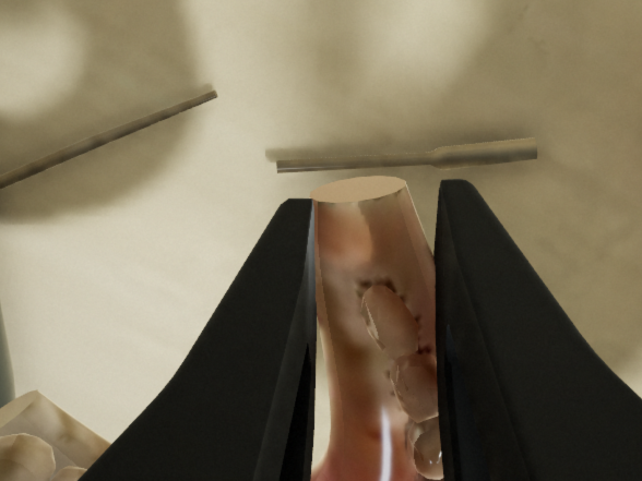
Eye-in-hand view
The thin metal rod at (34, 167) sits 8.1 cm from the gripper's fingertips.
